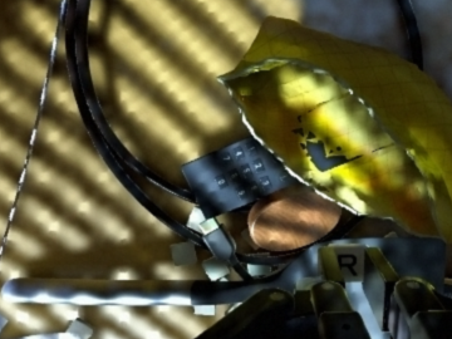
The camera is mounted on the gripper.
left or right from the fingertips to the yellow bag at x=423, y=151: right
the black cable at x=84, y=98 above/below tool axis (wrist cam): up: 7.8 centimeters
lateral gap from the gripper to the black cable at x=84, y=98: left: 17.4 centimeters
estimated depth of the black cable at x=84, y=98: 25.7 centimeters
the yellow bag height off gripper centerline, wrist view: up: 4.4 centimeters
